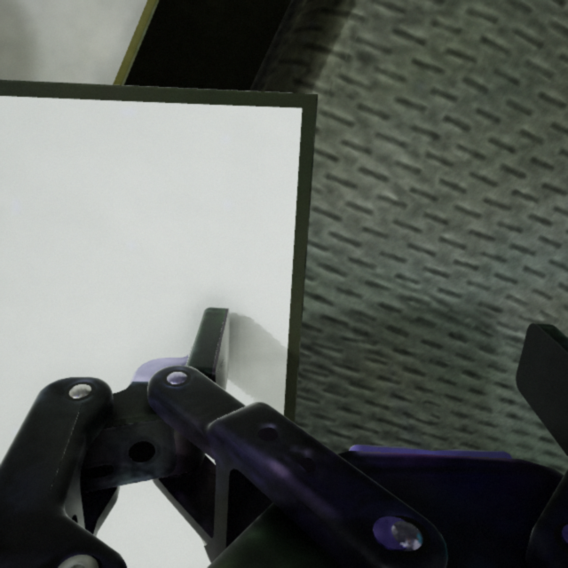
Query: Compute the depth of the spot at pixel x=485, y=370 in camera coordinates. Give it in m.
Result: 0.332
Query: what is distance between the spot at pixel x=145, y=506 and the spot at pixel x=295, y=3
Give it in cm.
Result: 31.1
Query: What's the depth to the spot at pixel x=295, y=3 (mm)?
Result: 348
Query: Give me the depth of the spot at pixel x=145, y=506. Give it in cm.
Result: 18.1
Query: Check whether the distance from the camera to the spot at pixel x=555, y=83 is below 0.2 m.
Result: no
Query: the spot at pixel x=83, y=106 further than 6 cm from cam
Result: yes
